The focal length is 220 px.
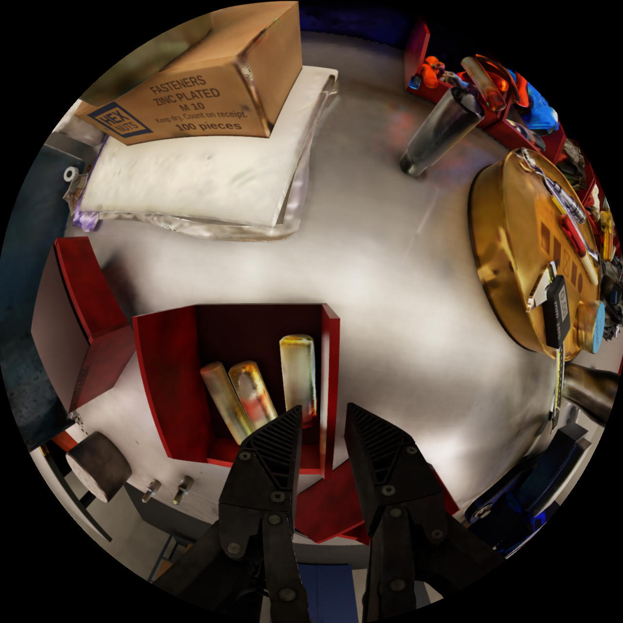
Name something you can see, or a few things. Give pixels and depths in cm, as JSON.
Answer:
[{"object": "grey cylinder", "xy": [116, 456], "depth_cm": 16.8}, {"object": "pale tube", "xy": [300, 372], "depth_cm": 12.8}, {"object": "red parts bin", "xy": [82, 356], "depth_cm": 8.6}]

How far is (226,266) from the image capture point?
0.502 ft

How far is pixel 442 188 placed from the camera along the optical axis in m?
0.145

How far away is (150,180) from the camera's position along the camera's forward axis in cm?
13.0

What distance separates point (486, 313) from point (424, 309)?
0.074 m

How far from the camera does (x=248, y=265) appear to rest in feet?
0.502

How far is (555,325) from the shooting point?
0.101 metres

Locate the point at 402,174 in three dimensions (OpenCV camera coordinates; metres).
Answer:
(0.075, -0.113, 0.144)

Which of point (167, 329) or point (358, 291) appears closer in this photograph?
point (167, 329)

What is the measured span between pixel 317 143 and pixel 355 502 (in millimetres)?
287

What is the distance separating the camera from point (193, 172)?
0.429 ft

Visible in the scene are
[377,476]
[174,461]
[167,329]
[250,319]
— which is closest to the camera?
[377,476]

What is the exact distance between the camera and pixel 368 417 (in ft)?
0.343

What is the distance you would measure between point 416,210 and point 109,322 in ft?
0.798

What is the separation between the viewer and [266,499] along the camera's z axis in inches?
2.03

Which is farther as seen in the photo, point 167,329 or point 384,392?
point 384,392

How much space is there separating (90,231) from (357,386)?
1.082ft

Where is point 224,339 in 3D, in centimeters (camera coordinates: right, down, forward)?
(-6.3, 2.0, 14.7)
